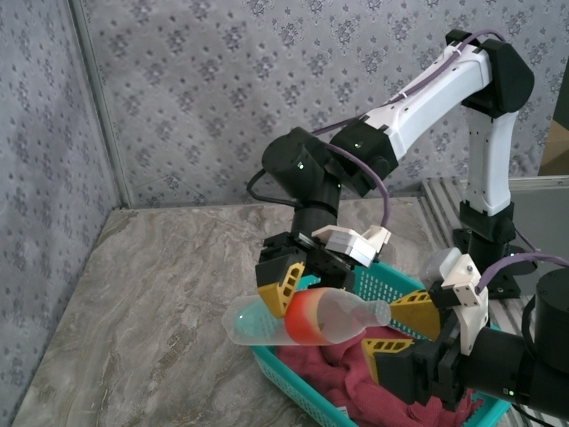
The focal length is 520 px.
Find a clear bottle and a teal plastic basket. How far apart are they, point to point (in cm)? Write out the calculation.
Clear bottle: pixel (339, 314), depth ≈ 53.4 cm
Teal plastic basket: pixel (275, 375), depth ≈ 75.5 cm
Gap across the image ≈ 14.7 cm
Depth gap = 75.5 - 53.4 = 22.1 cm
Distance = sqrt(gap across the image^2 + depth gap^2) = sqrt(14.7^2 + 22.1^2) = 26.5 cm
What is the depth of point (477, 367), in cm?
44.6
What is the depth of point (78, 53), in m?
1.048
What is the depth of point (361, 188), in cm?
66.7
